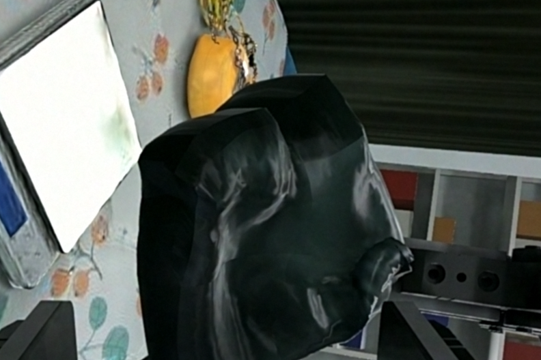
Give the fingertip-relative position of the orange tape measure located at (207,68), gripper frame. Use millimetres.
left: 16 mm, up: 65 mm and forward: 324 mm
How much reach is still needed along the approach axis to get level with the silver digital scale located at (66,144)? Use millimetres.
160 mm
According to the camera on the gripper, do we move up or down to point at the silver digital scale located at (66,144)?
up
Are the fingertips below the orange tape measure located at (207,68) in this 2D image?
yes
